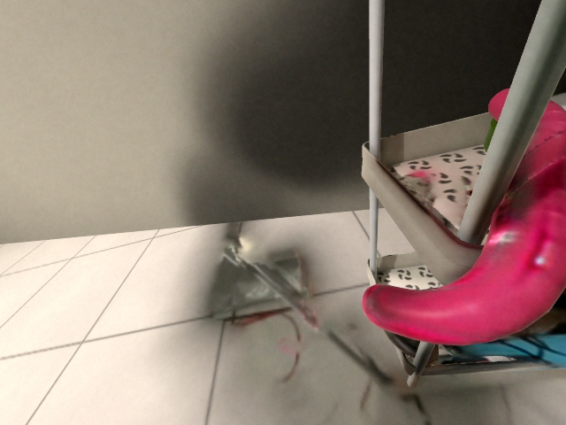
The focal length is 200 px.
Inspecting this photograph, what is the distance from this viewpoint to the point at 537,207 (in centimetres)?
8.9

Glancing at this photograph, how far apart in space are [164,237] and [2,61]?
0.650 metres

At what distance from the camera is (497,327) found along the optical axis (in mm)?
79

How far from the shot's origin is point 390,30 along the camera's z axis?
0.384 m

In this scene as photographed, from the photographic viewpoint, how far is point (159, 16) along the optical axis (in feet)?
1.406

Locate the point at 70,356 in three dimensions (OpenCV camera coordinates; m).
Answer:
(-0.532, 0.360, 0.499)

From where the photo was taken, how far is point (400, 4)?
0.362 meters

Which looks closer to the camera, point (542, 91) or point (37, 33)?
point (542, 91)

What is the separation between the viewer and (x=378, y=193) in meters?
0.226

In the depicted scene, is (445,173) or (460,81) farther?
(460,81)

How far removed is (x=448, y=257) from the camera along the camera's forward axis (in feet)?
0.420

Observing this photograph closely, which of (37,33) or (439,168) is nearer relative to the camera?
(439,168)

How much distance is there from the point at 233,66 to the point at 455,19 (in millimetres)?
439

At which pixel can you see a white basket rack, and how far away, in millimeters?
(542, 57), 69 millimeters

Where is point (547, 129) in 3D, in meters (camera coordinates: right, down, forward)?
(0.151, -0.047, 0.114)

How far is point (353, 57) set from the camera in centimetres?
41.8

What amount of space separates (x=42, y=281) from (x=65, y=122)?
2.126 ft

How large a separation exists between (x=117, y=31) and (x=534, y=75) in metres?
0.711
